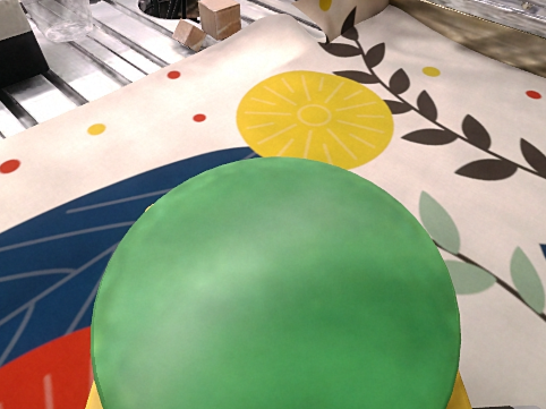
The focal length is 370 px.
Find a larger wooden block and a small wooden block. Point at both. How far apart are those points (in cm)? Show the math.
Larger wooden block: pixel (221, 15), depth ~ 36.4 cm
Small wooden block: pixel (185, 32), depth ~ 35.4 cm
Offset in the image plane ~ 3.9 cm
Depth offset = 36.4 - 35.4 = 1.0 cm
Straight-line distance = sqrt(offset in the image plane**2 + depth offset**2) = sqrt(3.9**2 + 1.0**2) = 4.0 cm
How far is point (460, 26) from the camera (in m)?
0.36
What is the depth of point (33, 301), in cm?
18.7
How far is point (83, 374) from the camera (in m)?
0.16
